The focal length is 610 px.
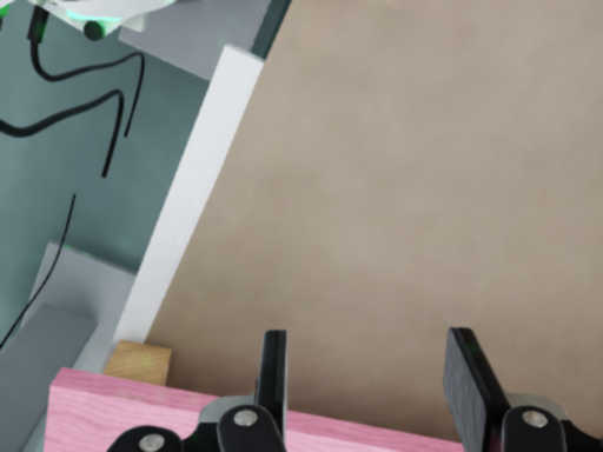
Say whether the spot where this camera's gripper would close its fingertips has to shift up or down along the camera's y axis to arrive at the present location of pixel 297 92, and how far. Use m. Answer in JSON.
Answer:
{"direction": "up", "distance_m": 0.125}

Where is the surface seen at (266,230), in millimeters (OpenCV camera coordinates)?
(-25, 3, 440)

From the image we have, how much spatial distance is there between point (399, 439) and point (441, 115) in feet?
0.717

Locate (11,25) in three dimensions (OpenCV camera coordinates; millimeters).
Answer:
(-525, -363, 1099)

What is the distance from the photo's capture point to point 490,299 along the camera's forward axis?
0.460 metres

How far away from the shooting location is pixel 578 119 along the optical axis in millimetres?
413

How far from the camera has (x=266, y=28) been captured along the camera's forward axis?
110.3 cm

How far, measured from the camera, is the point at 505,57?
0.398 meters

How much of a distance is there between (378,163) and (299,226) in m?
0.072

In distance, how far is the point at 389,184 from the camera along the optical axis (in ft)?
1.405

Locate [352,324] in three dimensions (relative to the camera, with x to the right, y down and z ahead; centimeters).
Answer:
(3.9, 7.6, 46.7)

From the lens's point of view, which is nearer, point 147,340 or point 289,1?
point 147,340

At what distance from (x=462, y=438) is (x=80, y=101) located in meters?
1.131

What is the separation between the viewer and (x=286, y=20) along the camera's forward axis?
39.0cm

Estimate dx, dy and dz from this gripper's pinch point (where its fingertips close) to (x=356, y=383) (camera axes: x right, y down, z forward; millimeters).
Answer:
(25, 89, 312)

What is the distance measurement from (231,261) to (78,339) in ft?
2.904

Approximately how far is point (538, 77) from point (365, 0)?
126mm

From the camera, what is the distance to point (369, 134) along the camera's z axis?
16.37 inches

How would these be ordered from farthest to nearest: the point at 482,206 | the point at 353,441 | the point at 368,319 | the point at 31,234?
the point at 31,234
the point at 368,319
the point at 482,206
the point at 353,441

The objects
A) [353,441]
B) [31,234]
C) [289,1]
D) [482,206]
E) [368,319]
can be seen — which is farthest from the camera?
[31,234]

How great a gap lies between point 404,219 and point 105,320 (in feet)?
3.301

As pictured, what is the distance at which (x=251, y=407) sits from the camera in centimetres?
12.9

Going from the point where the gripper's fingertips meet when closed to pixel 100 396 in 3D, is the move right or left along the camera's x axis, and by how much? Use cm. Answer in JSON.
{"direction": "left", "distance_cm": 14.3}

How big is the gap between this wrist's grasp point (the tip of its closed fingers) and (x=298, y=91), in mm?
264

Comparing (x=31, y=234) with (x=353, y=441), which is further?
(x=31, y=234)

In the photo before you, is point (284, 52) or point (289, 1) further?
point (289, 1)

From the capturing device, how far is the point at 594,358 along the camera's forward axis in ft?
1.572
